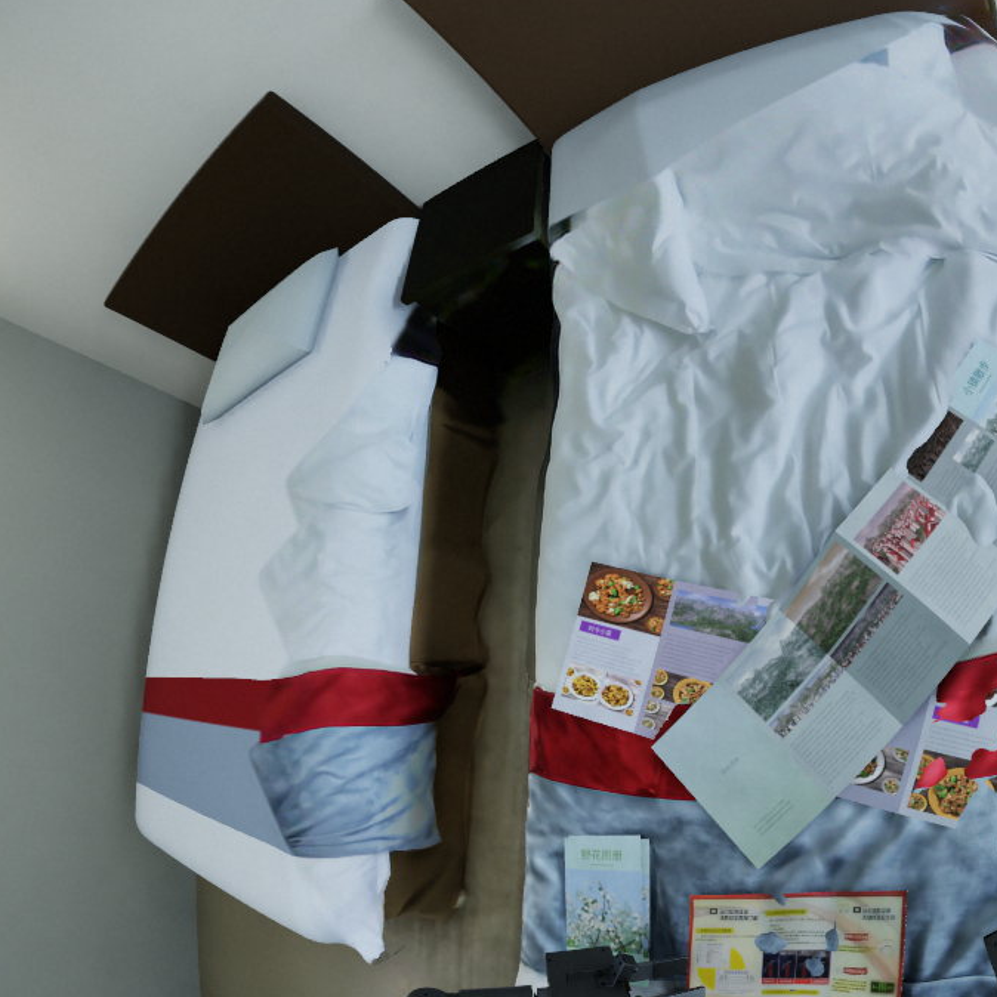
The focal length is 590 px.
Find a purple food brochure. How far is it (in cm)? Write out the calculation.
Position in the image: (638, 624)
Endpoints: (640, 735), (682, 582)
Span in pixels = √((682 - 640)² + (735 - 582)²) = 159 px
True span ≈ 21.9 cm
Depth = focal length × true span / span in pixels = 590 × 21.9 / 159 = 81.3 cm
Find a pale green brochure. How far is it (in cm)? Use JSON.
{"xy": [796, 710], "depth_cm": 67.1}
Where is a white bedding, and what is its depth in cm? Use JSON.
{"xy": [951, 207], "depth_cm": 61.0}
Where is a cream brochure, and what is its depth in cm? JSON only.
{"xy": [735, 977], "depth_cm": 59.9}
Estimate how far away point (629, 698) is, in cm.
80.5
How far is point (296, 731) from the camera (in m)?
1.197
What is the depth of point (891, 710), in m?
0.600
